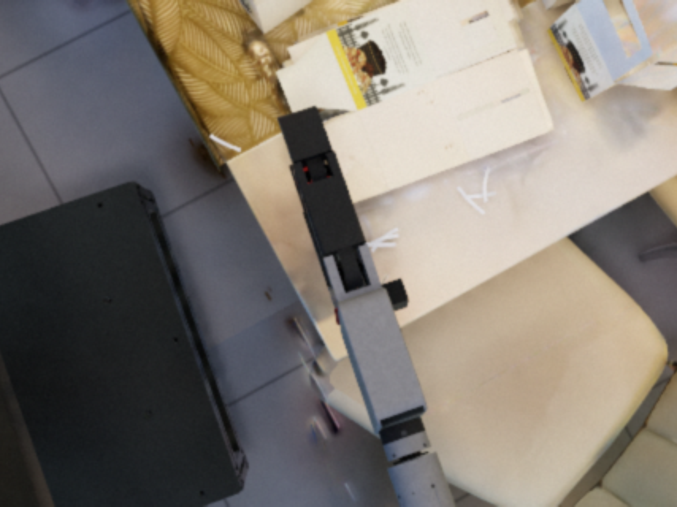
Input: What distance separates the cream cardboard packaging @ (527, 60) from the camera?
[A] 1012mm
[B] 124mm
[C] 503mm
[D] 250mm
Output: A
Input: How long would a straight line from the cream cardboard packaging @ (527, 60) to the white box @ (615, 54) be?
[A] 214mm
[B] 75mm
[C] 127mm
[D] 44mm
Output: C
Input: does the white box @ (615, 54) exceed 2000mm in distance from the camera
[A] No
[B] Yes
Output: A
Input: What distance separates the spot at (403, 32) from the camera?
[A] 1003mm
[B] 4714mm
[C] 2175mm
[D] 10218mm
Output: A
